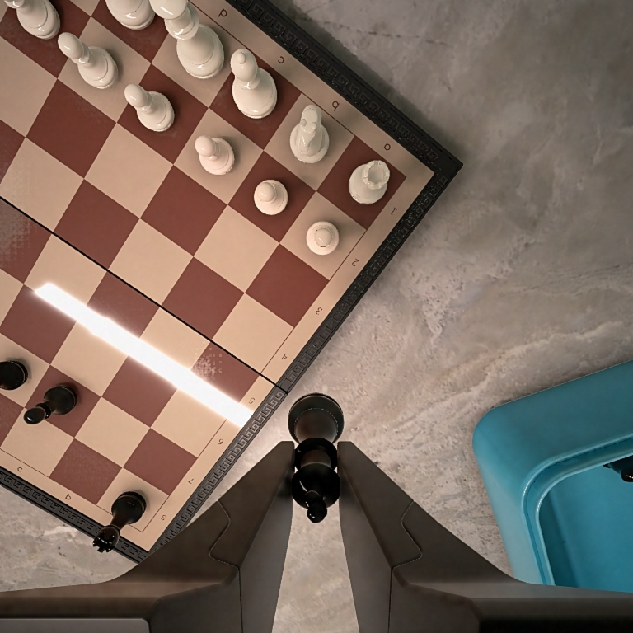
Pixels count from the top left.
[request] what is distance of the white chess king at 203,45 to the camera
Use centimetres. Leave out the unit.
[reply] 14.5
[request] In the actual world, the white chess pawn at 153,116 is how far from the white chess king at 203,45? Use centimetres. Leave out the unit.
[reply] 3.6
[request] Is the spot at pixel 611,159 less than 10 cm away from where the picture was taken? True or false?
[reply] false
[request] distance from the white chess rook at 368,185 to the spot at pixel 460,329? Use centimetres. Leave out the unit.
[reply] 10.4
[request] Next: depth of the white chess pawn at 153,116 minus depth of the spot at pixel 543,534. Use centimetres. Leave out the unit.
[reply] -7.0
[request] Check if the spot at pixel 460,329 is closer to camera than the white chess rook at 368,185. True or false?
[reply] false
